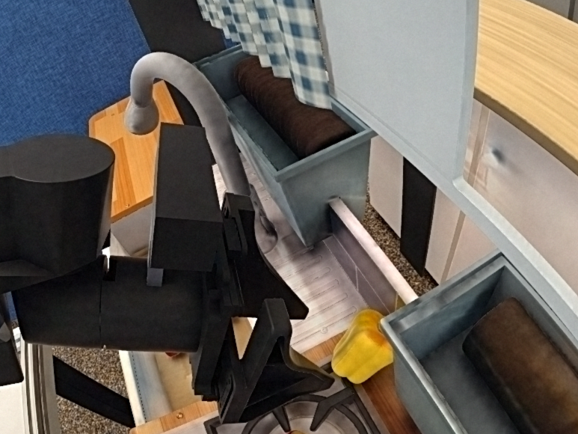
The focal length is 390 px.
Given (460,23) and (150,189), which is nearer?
(460,23)

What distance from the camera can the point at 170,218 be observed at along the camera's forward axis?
134mm

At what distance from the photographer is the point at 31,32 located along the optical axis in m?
0.635

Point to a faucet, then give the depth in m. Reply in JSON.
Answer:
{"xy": [158, 63], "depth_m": 0.306}

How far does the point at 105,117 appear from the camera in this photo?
77.3 cm

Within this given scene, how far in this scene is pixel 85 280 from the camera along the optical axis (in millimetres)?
184

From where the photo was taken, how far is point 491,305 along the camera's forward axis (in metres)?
0.229

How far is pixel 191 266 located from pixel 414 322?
122 millimetres

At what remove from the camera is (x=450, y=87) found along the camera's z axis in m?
0.124

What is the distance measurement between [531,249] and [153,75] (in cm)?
31.7

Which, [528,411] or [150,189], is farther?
[150,189]

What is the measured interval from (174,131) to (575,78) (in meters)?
0.594

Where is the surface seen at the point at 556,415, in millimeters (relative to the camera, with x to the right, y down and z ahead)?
(141, 100, 150)

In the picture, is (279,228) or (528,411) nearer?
(528,411)

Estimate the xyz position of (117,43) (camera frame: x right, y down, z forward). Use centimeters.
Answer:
(-37.4, -39.1, 74.9)

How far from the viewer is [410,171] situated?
2.563 feet

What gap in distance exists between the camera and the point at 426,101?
142mm
